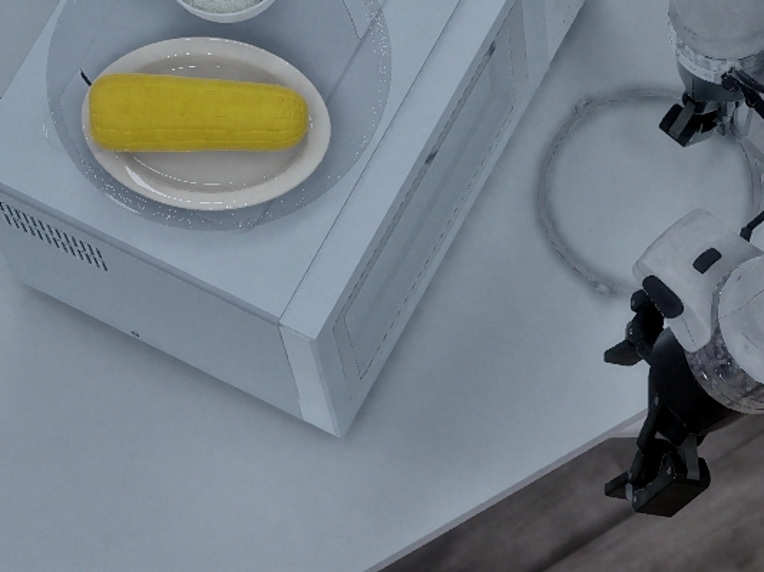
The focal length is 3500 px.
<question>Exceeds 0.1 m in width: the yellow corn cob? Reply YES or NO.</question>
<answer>NO.</answer>
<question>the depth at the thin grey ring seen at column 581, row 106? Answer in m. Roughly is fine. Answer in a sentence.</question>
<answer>From the viewpoint of this photo, the thin grey ring seen at column 581, row 106 is 2.8 m away.</answer>
